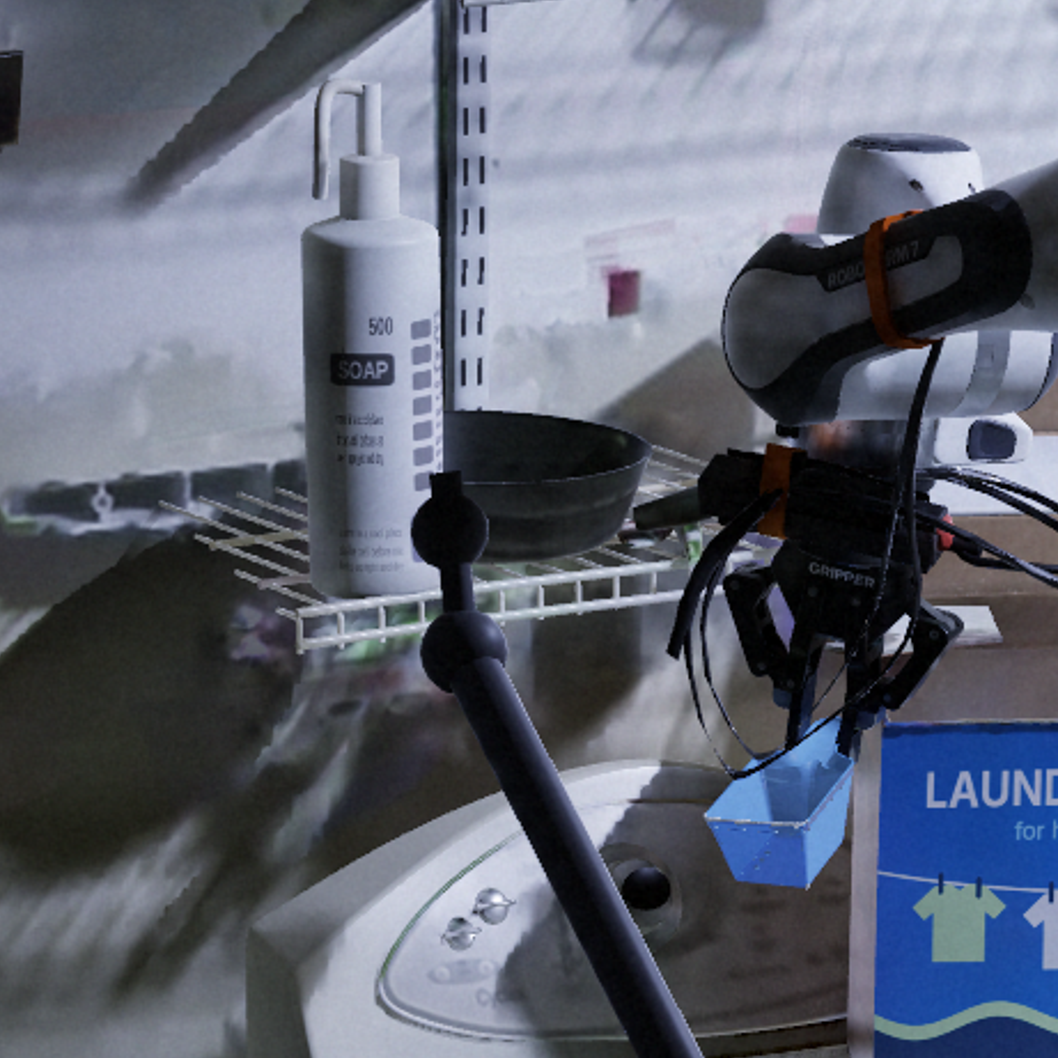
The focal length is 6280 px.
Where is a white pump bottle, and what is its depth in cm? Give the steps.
Pixel: (377, 455)
Edge pixels: (366, 83), (376, 596)
Size in pixels = √((376 − 366)² + (596 − 83)²) = 513 px
Real size ≈ 29.5 cm
Depth = focal length × real size ÷ size in pixels = 6280 × 29.5 ÷ 513 = 361.1 cm
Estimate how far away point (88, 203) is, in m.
3.843
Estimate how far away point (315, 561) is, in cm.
363.5
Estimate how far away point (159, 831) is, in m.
3.948
